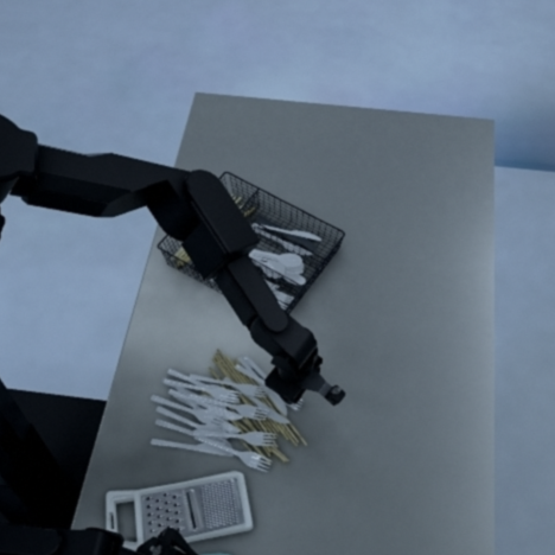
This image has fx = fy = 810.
As for the point at x=244, y=205 and the point at x=107, y=161, the farther away is the point at x=244, y=205.
Straight-line distance, the white fork near x=247, y=457 to the point at x=29, y=486: 0.58 m.
The distance from the point at x=107, y=161 to the point at x=244, y=205 is 0.50 m.
Taking depth into account, the point at x=112, y=196 and the point at x=332, y=236 are 0.60 m apart.
The camera is separated from the white fork near x=247, y=457 by 1.52 m.
Looking through the camera, the point at x=29, y=486 is about 1.80 m away.
The camera sees the point at x=197, y=509 at a depth of 1.45 m.
From the camera's viewpoint, the closer of the point at x=332, y=236 and the point at x=34, y=195 is the point at x=34, y=195.
